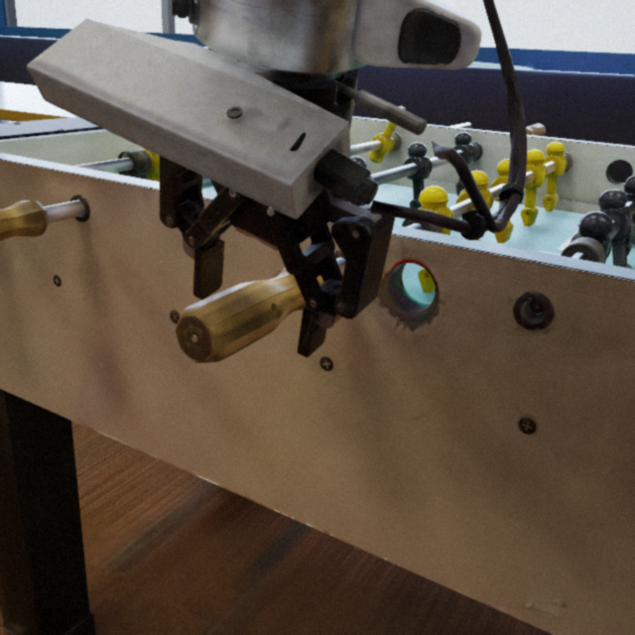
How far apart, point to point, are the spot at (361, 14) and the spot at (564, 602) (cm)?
44.9 cm.
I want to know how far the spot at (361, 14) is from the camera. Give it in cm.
28.6 cm.
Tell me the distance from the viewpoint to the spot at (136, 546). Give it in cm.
142.0 cm.
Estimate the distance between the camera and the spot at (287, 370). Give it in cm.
59.7 cm.
